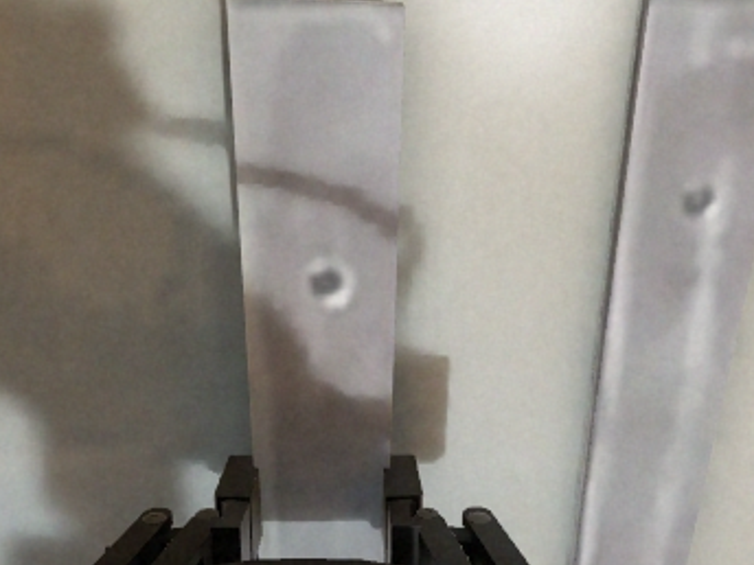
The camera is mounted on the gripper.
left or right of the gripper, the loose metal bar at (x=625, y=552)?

right

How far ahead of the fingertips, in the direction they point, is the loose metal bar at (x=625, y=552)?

1.9 cm

